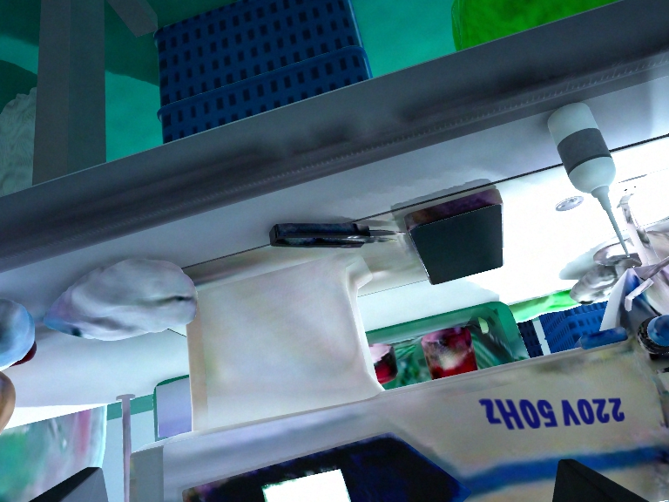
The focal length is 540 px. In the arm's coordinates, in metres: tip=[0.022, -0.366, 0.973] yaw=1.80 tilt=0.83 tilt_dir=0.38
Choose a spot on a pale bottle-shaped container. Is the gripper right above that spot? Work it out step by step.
Pale bottle-shaped container: at (584, 140)
Spot straight below the gripper: above the picture
Error right in the picture ~ 0.174 m
Error up in the picture ~ -0.139 m
Picture right, in the arm's axes = (cos(yaw), sin(yaw)) = (cos(1.80), sin(1.80)) = (-0.227, 0.974)
Picture up, in the arm's axes = (-sin(yaw), cos(yaw)) = (-0.974, -0.227)
Move = error right * picture right + error up * picture up = 0.174 * (-0.227, 0.974) + (-0.139) * (-0.974, -0.227) = (0.096, 0.201) m
Target = tip + move = (0.022, -0.366) + (0.096, 0.201) = (0.118, -0.165) m
Distance to move = sqrt(0.096**2 + 0.201**2) = 0.223 m
Lined up (within 0.02 m)? 0.223 >= 0.02, so no
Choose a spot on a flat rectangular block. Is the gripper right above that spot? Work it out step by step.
Flat rectangular block: at (467, 241)
Spot straight below the gripper: above the picture
Error right in the picture ~ 0.146 m
Error up in the picture ~ -0.295 m
Picture right, in the arm's axes = (cos(yaw), sin(yaw)) = (cos(1.80), sin(1.80)) = (-0.227, 0.974)
Picture up, in the arm's axes = (-sin(yaw), cos(yaw)) = (-0.974, -0.227)
Move = error right * picture right + error up * picture up = 0.146 * (-0.227, 0.974) + (-0.295) * (-0.974, -0.227) = (0.254, 0.209) m
Target = tip + move = (0.022, -0.366) + (0.254, 0.209) = (0.276, -0.157) m
Distance to move = sqrt(0.254**2 + 0.209**2) = 0.329 m
Lined up (within 0.02 m)? 0.329 >= 0.02, so no
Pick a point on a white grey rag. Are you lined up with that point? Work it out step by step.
White grey rag: at (132, 301)
Spot straight below the gripper: above the picture
Error right in the picture ~ -0.123 m
Error up in the picture ~ -0.268 m
Picture right, in the arm's axes = (cos(yaw), sin(yaw)) = (cos(1.80), sin(1.80)) = (-0.227, 0.974)
Picture up, in the arm's axes = (-sin(yaw), cos(yaw)) = (-0.974, -0.227)
Move = error right * picture right + error up * picture up = -0.123 * (-0.227, 0.974) + (-0.268) * (-0.974, -0.227) = (0.289, -0.059) m
Target = tip + move = (0.022, -0.366) + (0.289, -0.059) = (0.311, -0.425) m
Distance to move = sqrt(0.289**2 + (-0.059)**2) = 0.295 m
Lined up (within 0.02 m)? 0.295 >= 0.02, so no
